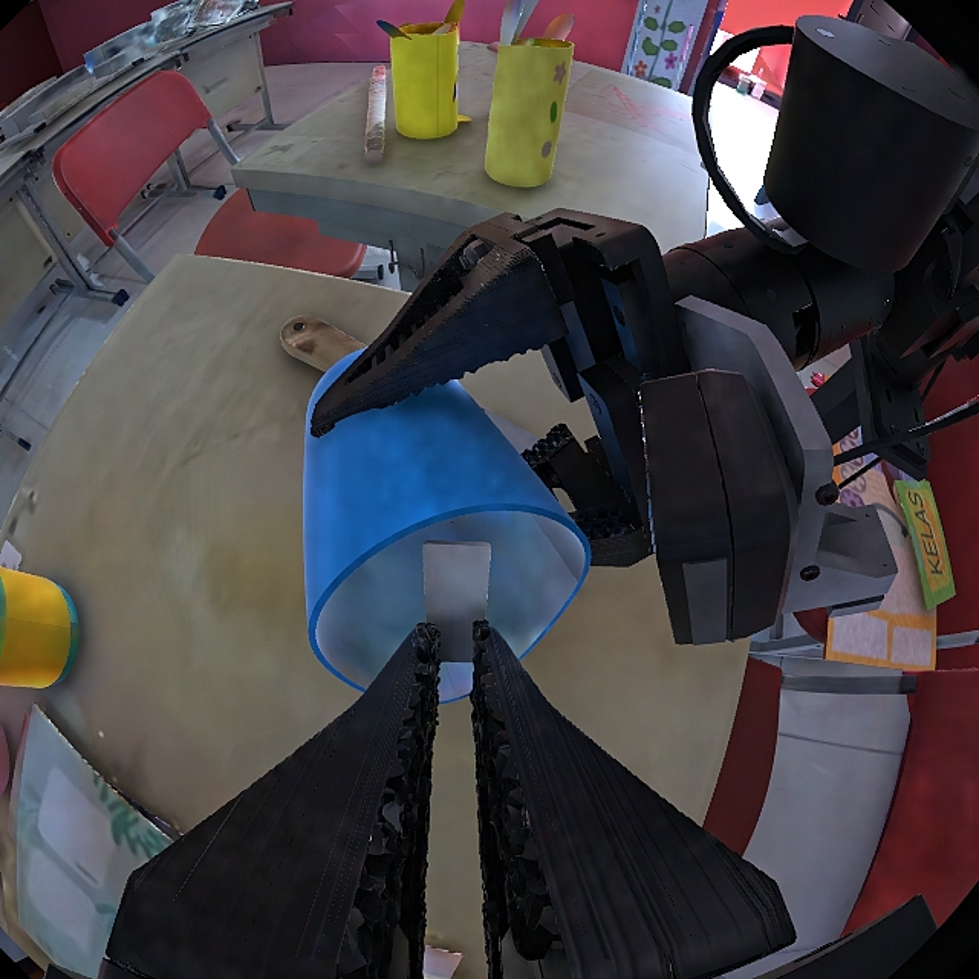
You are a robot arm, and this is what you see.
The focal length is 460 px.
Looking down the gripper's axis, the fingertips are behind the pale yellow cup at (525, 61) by 28.1 cm.
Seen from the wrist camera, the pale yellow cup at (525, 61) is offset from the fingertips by 4.7 cm to the right.
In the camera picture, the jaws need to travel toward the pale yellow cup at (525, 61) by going up.
